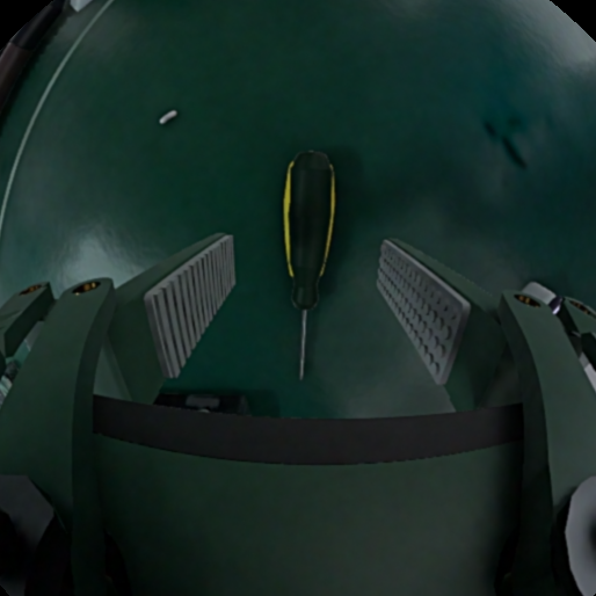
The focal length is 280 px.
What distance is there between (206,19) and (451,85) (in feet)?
0.528

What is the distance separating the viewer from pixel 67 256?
0.566ft

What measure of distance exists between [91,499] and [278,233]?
16.3 cm

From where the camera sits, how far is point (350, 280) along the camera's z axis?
0.577 ft

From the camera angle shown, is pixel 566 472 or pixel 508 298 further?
pixel 508 298

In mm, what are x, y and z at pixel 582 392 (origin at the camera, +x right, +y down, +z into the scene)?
(29, 9, 16)

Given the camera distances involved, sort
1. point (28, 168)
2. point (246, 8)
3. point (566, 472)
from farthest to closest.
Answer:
point (28, 168) → point (246, 8) → point (566, 472)

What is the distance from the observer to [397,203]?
156 millimetres

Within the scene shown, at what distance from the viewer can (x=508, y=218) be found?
15.2cm

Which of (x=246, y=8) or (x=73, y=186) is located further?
(x=73, y=186)

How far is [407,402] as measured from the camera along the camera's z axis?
0.709 ft

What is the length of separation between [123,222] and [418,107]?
0.205 meters

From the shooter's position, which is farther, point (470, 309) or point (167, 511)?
point (470, 309)

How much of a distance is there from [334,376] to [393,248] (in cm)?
13.3

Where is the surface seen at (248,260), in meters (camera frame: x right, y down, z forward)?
(-0.031, -0.024, 0.173)

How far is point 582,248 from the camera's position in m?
0.152

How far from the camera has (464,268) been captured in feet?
0.553

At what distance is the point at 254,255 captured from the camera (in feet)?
0.563

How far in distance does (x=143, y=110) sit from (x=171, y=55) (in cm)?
4.3

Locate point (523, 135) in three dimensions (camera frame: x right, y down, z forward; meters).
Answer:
(0.158, -0.120, 0.127)

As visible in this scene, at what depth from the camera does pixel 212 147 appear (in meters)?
0.146

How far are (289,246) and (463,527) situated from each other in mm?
148

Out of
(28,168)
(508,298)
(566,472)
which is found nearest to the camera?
(566,472)
